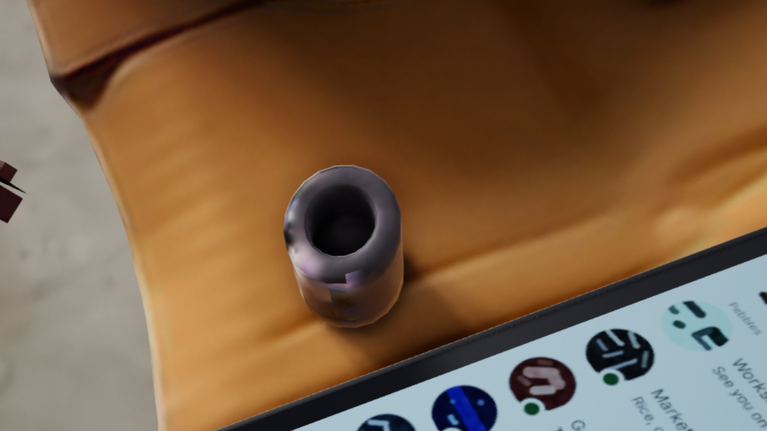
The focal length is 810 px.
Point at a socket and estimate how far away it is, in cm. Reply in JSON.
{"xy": [330, 253], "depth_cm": 16.0}
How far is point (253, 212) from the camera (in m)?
0.183
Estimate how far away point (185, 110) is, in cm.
20.1
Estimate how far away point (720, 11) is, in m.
0.189
